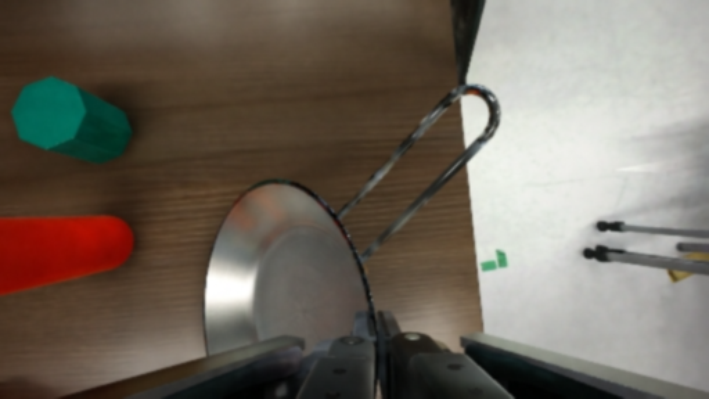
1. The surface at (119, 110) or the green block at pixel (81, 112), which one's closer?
The green block at pixel (81, 112)
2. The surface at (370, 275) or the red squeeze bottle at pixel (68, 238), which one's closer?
The red squeeze bottle at pixel (68, 238)
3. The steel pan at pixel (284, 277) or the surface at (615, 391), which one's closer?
The surface at (615, 391)
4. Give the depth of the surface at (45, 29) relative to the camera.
22.6 cm
